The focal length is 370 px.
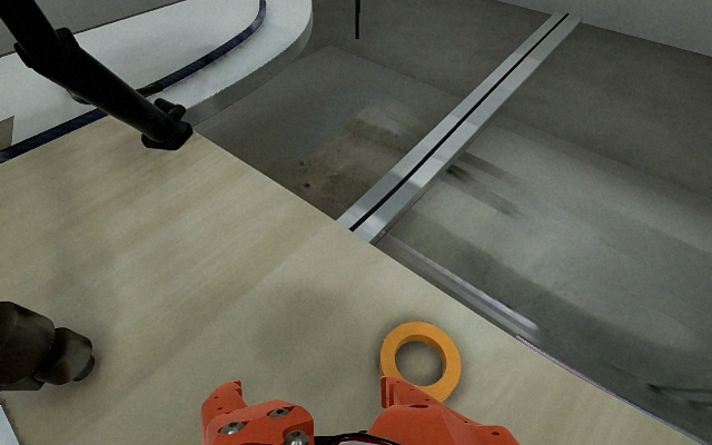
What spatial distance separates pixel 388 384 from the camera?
0.447 ft

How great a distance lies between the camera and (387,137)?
1.552 metres

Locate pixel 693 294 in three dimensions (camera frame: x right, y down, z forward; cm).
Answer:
(98.0, 20.8, 106.4)

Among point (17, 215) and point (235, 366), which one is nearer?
point (235, 366)

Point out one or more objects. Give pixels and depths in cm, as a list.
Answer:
- orange circle [439,343]: 19.8 cm

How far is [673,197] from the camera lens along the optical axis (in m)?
1.321

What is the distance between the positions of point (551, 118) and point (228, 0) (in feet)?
4.898

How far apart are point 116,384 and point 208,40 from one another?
49.6cm

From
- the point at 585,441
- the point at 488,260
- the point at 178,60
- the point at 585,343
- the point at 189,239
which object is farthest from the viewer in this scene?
the point at 488,260

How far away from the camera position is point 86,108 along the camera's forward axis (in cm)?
41.7

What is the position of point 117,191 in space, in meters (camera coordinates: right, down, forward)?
(-0.187, -0.024, 0.287)

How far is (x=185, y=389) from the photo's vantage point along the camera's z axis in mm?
191

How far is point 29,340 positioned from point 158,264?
0.291 ft

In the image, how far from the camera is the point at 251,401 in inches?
7.40

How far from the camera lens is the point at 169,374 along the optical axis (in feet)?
0.645

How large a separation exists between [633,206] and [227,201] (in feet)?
4.849

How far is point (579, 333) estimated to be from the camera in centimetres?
98.7

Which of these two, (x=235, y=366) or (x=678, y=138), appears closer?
(x=235, y=366)
